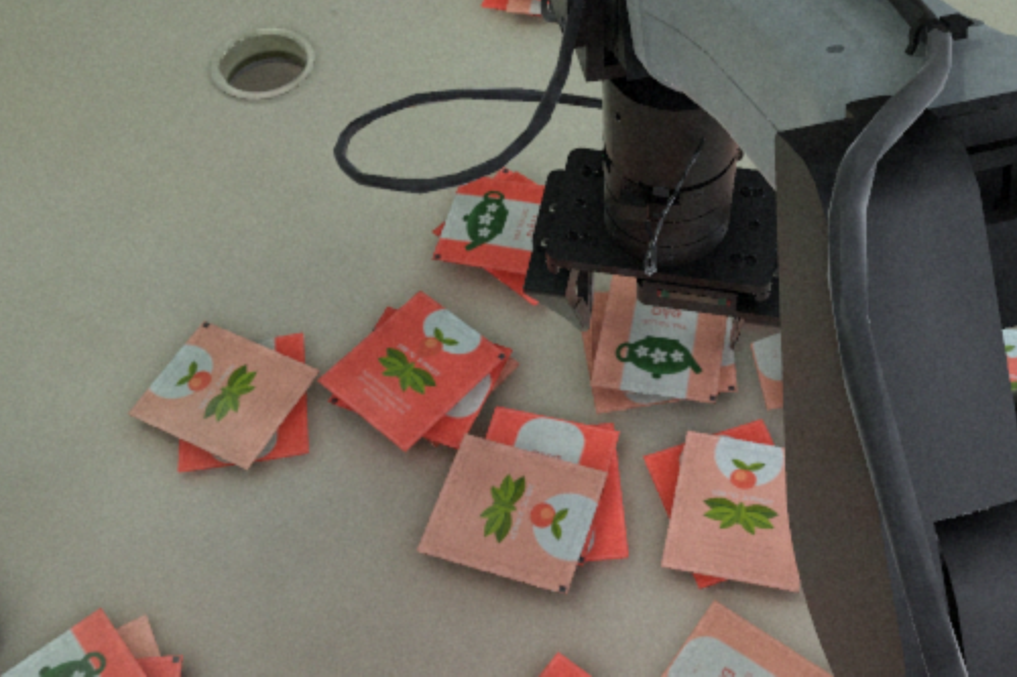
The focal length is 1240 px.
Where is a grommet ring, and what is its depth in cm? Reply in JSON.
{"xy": [273, 47], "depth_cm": 82.2}
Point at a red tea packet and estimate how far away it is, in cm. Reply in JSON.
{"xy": [293, 434], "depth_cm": 63.3}
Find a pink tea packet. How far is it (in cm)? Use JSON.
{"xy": [241, 411], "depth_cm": 63.2}
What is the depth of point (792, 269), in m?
0.242
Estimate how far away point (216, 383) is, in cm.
64.2
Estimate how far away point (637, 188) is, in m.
0.509
